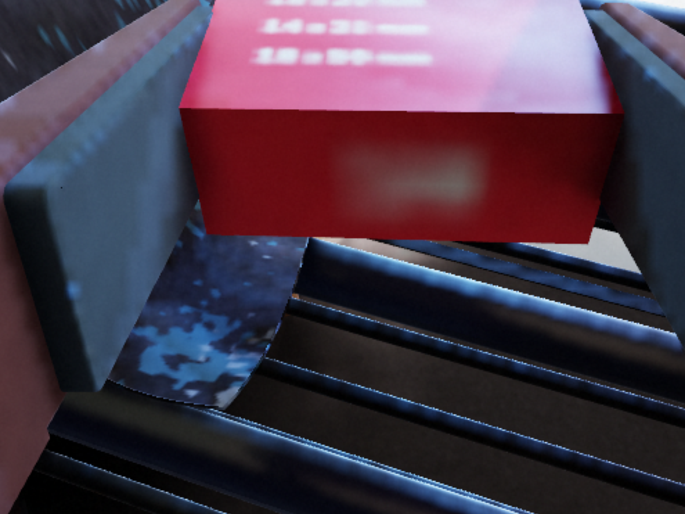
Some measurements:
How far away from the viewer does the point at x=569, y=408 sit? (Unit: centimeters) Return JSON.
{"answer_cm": 65.9}
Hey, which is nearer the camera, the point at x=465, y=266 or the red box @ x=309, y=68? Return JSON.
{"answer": "red box @ x=309, y=68"}
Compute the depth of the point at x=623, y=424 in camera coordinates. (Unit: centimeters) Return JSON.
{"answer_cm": 64.6}
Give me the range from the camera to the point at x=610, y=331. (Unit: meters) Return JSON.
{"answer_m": 0.141}
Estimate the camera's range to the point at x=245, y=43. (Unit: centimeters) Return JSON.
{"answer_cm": 9.1}
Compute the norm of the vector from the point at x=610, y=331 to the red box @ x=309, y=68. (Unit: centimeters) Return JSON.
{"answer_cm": 9.0}
